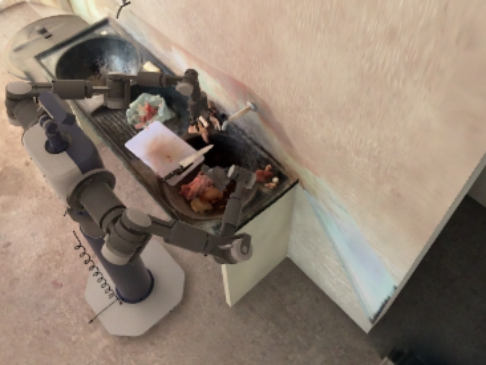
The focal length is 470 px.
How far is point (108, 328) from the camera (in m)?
2.46
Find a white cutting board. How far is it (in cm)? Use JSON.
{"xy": [162, 145], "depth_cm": 219.1}
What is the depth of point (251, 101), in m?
1.98
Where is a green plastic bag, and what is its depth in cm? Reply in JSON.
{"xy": [136, 121], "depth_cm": 236.0}
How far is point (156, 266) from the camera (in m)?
2.67
